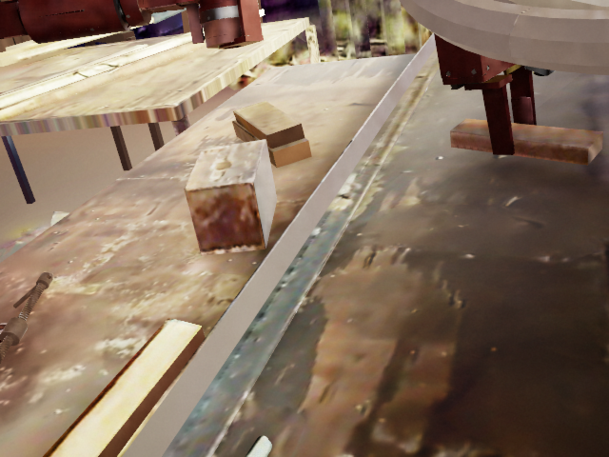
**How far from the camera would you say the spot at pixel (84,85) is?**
~6.7 ft

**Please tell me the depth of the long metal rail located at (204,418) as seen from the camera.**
~1.4 ft

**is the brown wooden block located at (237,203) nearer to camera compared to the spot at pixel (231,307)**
No

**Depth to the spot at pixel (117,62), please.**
~7.3 ft

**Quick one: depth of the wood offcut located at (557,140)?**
~2.1 ft

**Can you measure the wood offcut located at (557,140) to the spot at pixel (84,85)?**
~5.7 ft

